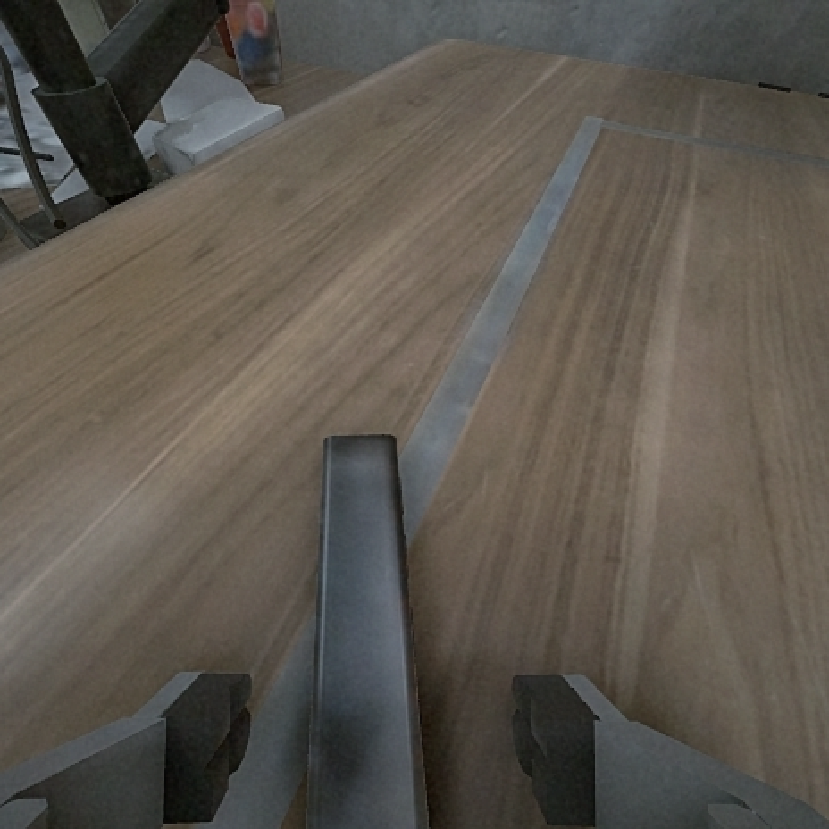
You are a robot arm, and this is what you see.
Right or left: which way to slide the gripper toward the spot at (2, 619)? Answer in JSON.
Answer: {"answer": "left"}
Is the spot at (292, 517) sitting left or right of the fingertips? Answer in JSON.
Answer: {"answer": "left"}
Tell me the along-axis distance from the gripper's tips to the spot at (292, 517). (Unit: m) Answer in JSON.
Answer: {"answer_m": 0.044}
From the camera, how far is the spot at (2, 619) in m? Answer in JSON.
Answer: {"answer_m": 0.107}
